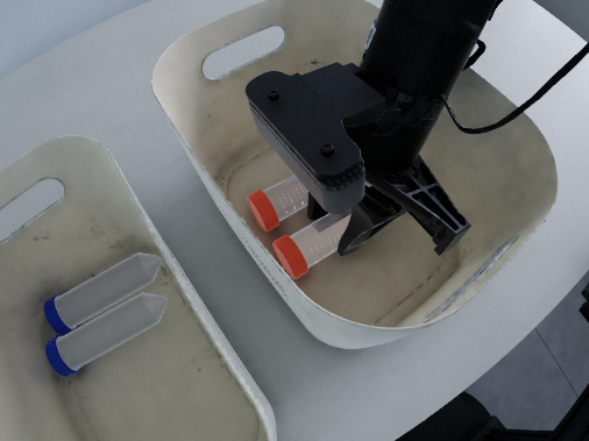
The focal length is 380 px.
Q: Please identify which of pixel (341, 321) and the blue capped tube at (149, 306) is nearest the camera.
A: pixel (341, 321)
Q: 28 centimetres: is pixel (389, 130) farther than that from the camera?
A: No.
Q: distance from camera to pixel (313, 48) (cm)?
A: 31.0
Q: Depth-wise, pixel (170, 76) or pixel (282, 306): which comes first?
A: pixel (170, 76)
Q: From this vantage point, how far off is pixel (298, 250) (cm)?
A: 28.0
Q: If I drew a straight line from the blue capped tube at (149, 306) to pixel (313, 48), how long would it be (cm)?
A: 25.9
Q: What is the distance between the camera and pixel (288, 329) (cm)?
A: 28.9
